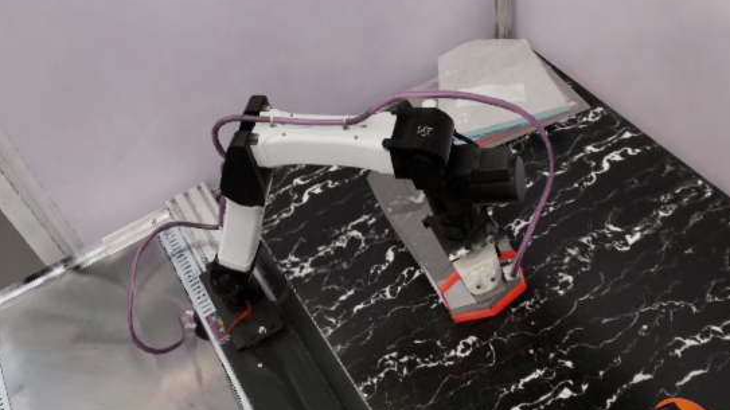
Tell me the distance between the camera and pixel (694, 66). Use m. -> About 1.27 m.
Checking: how far is pixel (518, 339) from my camera right now (m)? -> About 1.22 m.
I'd like the distance from the camera to pixel (381, 339). Use m. -> About 1.25 m.
Estimate the camera's range to pixel (698, 385). Use m. -> About 1.14 m.
How much distance separates the camera from pixel (319, 3) (m)? -> About 1.40 m.
If I'm looking through this camera, how far away is pixel (39, 105) (m)? -> About 1.23 m.
